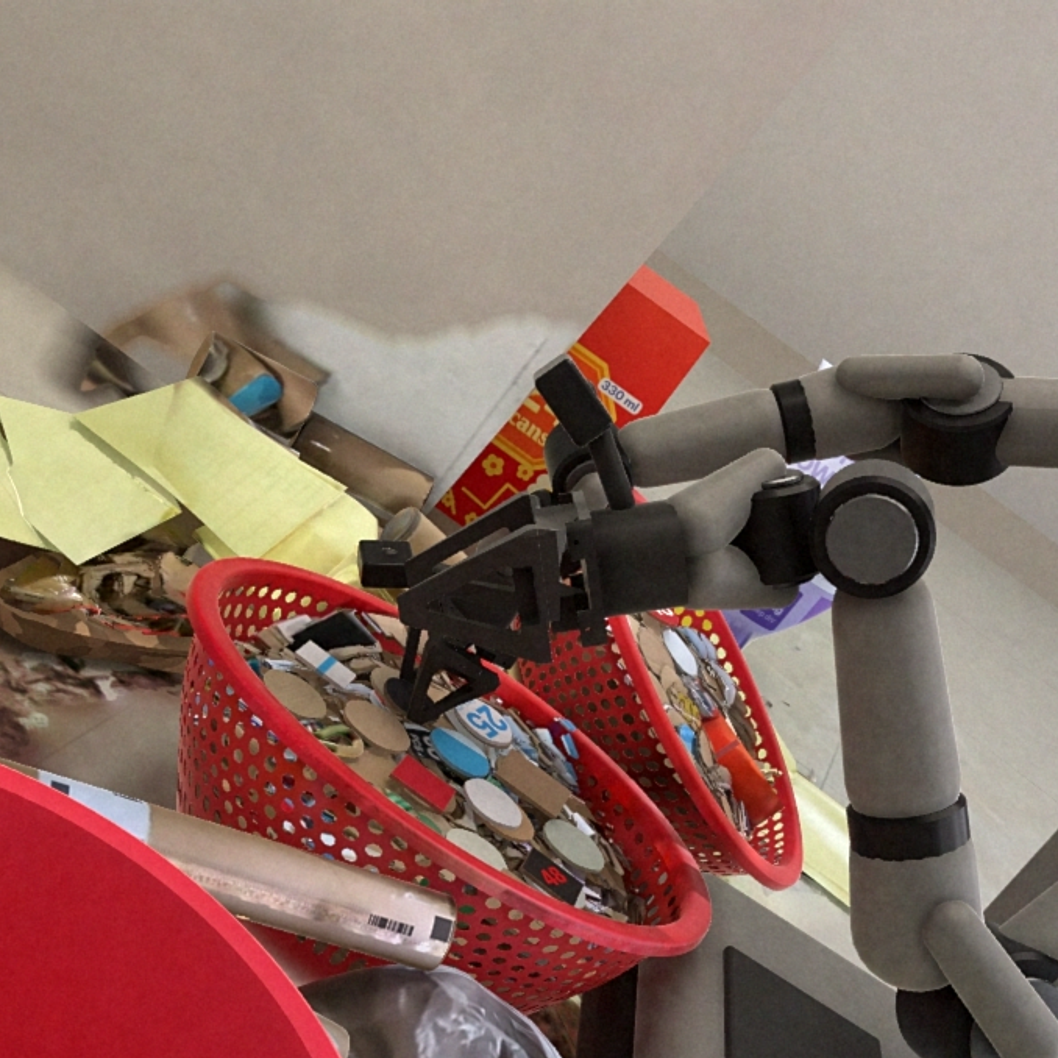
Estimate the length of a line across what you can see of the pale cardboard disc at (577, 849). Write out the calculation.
Actual size ≈ 5.9 cm
Opposite edges: (548, 820), (599, 871)
Size in pixels = √((599 - 548)² + (871 - 820)²) = 72 px
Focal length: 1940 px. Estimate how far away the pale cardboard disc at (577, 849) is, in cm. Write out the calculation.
Depth = focal length × actual size / size in pixels = 1940 × 5.9 / 72 = 159.0 cm
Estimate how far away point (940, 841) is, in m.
1.01
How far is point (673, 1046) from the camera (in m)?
1.38
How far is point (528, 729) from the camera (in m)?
1.68
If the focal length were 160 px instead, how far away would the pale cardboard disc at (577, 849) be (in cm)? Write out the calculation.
Depth = focal length × actual size / size in pixels = 160 × 5.9 / 72 = 13.1 cm
